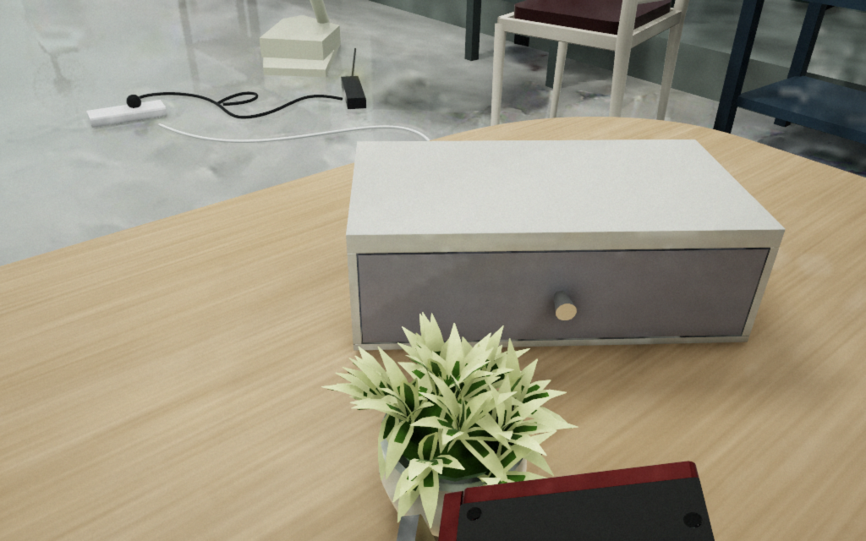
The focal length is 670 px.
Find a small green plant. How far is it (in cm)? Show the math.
Pixel: (451, 422)
Opposite edges: (378, 455), (535, 366)
Size in the image = √((535 − 378)² + (455 − 366)²) = 180 px
Actual size ≈ 8.0 cm
Distance = focal length × actual size / size in the image = 670 × 8.0 / 180 = 29.8 cm
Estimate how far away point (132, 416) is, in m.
0.361
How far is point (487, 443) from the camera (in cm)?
28.4
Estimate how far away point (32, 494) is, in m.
0.317
